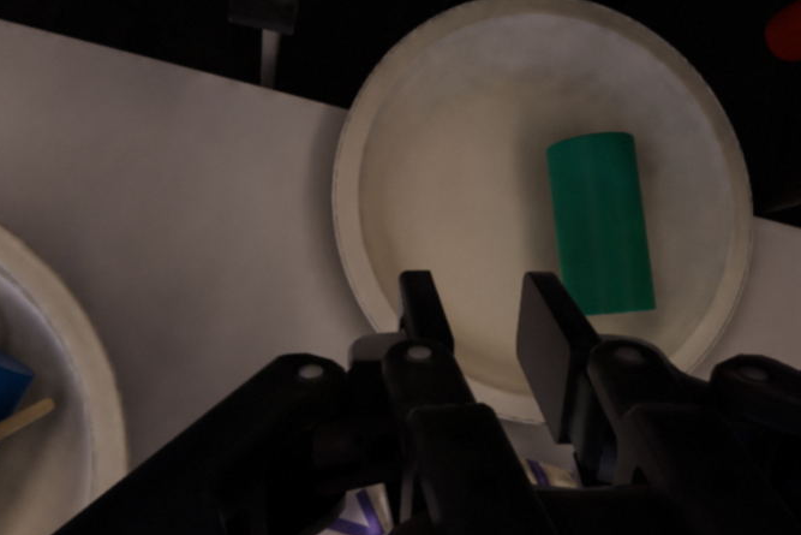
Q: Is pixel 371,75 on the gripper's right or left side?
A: left
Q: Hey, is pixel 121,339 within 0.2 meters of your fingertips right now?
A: yes
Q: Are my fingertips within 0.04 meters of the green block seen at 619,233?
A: no
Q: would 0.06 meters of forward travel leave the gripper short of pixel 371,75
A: yes
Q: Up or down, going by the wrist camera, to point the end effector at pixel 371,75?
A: up
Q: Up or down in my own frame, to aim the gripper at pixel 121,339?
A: down
